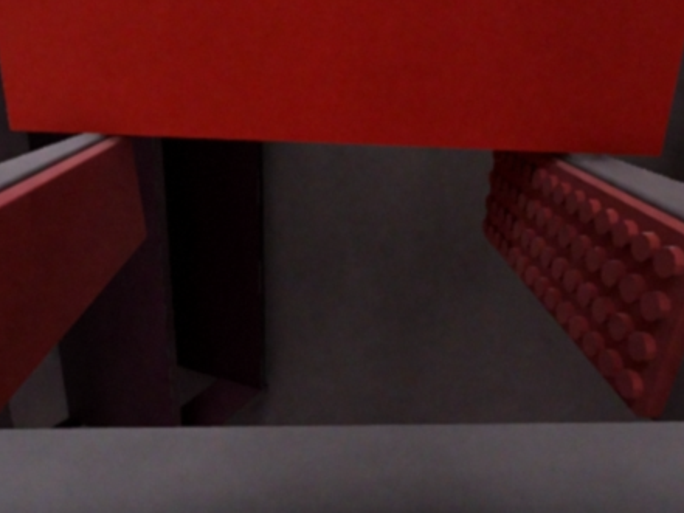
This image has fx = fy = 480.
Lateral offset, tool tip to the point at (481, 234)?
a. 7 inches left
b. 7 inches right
b
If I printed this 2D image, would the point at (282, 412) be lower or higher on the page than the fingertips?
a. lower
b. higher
a
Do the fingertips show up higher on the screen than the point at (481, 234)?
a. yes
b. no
a
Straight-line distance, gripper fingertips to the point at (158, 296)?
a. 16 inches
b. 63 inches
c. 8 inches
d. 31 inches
a
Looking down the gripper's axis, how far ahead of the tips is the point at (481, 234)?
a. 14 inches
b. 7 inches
a
